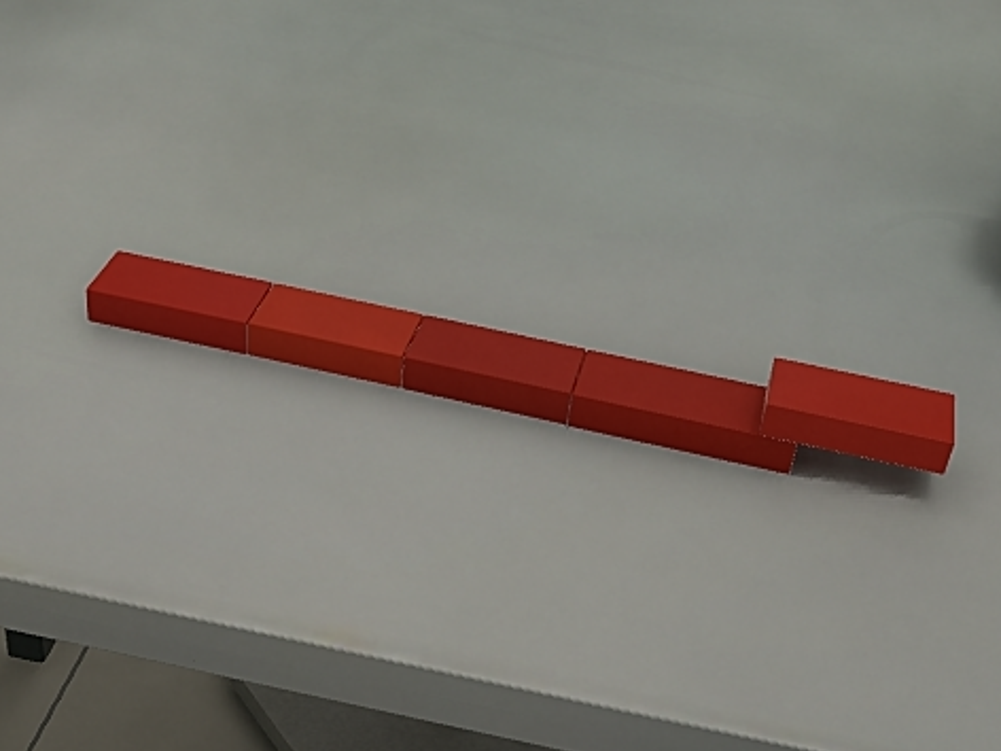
Along its longest axis, how long is the red block at (x=297, y=317)?
Probably 54 mm.
What is the longest dimension of the dark red block at (x=516, y=378)?
That's around 57 mm.
